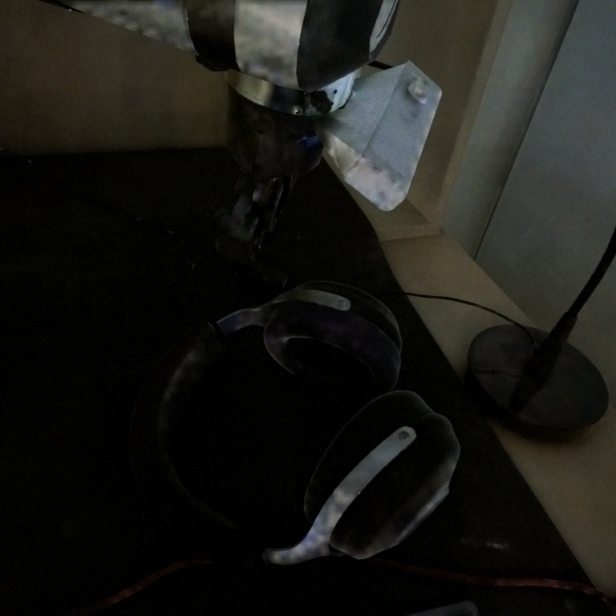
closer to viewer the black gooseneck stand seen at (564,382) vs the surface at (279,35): the surface at (279,35)
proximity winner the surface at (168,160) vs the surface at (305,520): the surface at (305,520)
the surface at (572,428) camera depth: 40 cm
